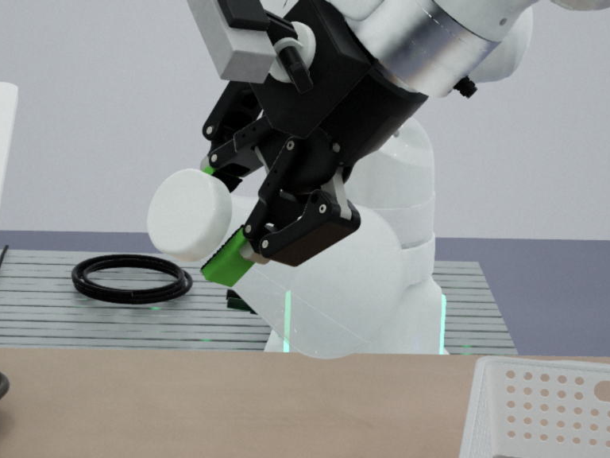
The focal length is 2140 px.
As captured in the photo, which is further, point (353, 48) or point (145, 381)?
point (145, 381)

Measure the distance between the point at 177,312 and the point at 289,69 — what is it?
93.9cm

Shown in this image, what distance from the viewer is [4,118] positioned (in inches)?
107.34

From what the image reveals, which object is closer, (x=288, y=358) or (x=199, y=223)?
(x=199, y=223)

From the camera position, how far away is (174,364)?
1635 millimetres

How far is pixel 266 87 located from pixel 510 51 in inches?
24.46

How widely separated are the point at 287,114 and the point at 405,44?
7.9 centimetres

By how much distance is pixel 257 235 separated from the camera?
50.27 inches

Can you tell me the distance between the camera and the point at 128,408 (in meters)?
1.552

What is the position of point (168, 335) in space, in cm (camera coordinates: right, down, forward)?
(-13.0, 10.1, 204.6)

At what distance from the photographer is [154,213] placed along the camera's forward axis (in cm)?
130.2

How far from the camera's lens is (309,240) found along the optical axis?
125.2 cm

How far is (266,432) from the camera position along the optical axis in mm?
1523

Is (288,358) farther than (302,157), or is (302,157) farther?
(288,358)

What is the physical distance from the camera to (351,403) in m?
1.579

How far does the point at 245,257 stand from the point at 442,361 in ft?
1.372

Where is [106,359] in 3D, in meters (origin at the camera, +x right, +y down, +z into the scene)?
(-0.152, 0.099, 1.640)
